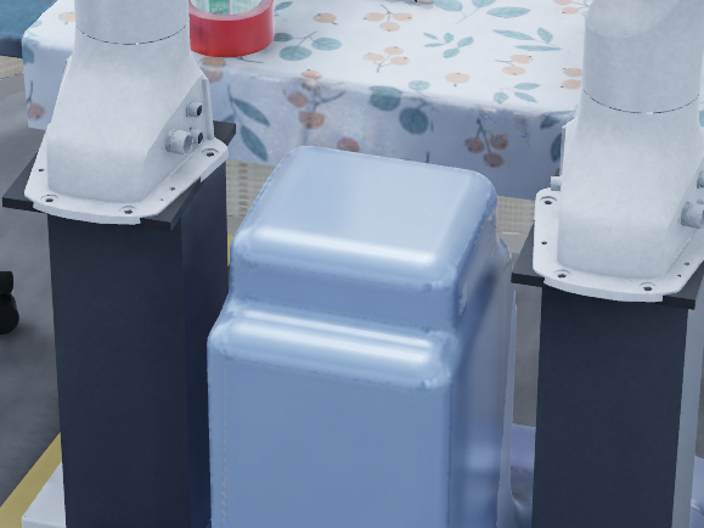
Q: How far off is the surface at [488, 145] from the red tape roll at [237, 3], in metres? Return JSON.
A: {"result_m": 0.33}
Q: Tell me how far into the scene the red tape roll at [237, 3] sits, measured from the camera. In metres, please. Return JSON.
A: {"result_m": 2.98}
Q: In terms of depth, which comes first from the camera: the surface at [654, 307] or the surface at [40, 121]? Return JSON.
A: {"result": "surface at [654, 307]"}
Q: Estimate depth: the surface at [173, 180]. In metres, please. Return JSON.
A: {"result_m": 2.67}
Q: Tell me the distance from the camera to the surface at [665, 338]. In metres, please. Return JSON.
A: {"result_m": 2.61}
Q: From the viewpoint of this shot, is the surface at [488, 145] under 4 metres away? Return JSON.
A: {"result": true}
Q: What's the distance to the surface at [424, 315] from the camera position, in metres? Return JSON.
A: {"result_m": 2.53}
